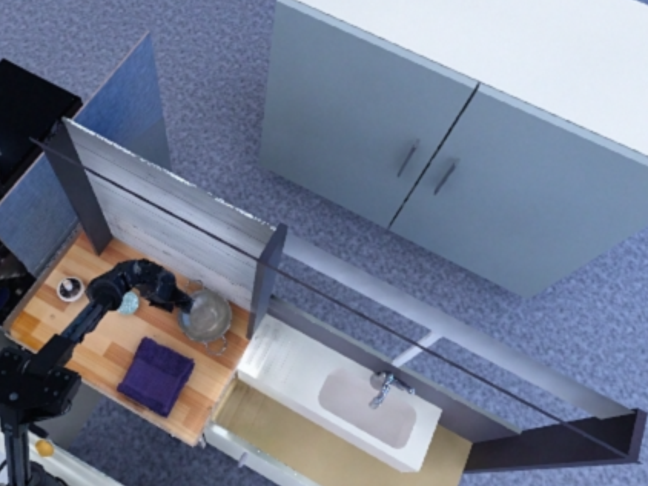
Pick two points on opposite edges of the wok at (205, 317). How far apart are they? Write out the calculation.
Actual span ≈ 9.7 cm
Edges: (190, 338), (221, 295)
Apparent span = √((221 - 190)² + (338 - 295)²) = 53 px
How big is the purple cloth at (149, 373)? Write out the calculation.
Actual span ≈ 9.9 cm
Edges: (132, 364), (181, 389)
Apparent span = √((181 - 132)² + (389 - 364)²) = 55 px
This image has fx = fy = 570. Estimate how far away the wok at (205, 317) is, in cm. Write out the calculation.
Distance = focal length × actual span / apparent span = 570 × 9.7 / 53 = 104.3 cm
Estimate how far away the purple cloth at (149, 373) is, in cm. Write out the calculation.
Distance = focal length × actual span / apparent span = 570 × 9.9 / 55 = 102.6 cm
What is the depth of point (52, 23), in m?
2.05
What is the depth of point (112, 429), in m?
1.47
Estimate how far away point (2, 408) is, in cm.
64.1
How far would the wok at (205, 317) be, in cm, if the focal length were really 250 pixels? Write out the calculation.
Distance = focal length × actual span / apparent span = 250 × 9.7 / 53 = 45.8 cm
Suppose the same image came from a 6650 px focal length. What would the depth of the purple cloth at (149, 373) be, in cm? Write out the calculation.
Distance = focal length × actual span / apparent span = 6650 × 9.9 / 55 = 1197.0 cm
